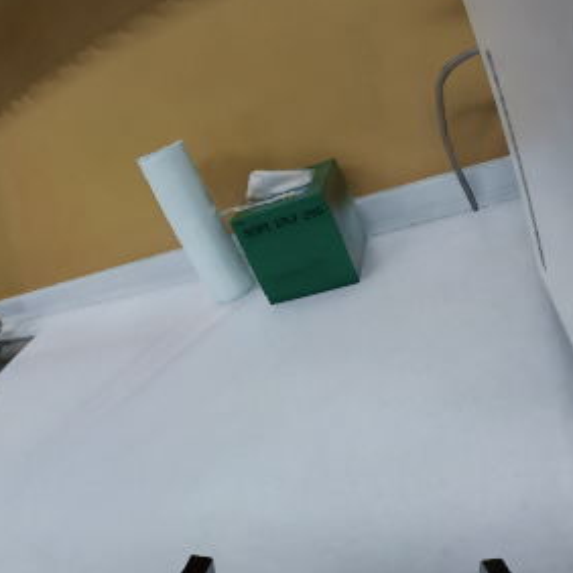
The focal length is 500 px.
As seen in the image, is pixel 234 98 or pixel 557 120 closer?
pixel 557 120

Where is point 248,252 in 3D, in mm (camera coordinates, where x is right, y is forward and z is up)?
(-43, 579, 38)

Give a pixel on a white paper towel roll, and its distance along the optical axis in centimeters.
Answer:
[192, 194], 60.2 centimeters

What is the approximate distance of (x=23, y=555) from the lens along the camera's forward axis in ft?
1.250

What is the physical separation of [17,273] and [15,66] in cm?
45.3

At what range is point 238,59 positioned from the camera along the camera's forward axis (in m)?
0.607

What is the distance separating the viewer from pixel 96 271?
902mm

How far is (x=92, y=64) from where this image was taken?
67.2 centimetres

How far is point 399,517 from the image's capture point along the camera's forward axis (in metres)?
0.290

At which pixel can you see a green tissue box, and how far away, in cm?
(332, 240), 54.3 cm

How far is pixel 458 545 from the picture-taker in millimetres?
254

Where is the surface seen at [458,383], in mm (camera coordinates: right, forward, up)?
(129, 367, -76)

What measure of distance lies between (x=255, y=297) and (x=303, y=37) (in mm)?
334

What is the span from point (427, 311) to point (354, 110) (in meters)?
0.286

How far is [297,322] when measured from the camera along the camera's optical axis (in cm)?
55.1

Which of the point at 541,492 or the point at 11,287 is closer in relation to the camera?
the point at 541,492

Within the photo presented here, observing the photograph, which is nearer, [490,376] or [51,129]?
[490,376]

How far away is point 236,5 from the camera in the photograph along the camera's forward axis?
56.7 cm

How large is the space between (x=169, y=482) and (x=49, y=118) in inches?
24.81
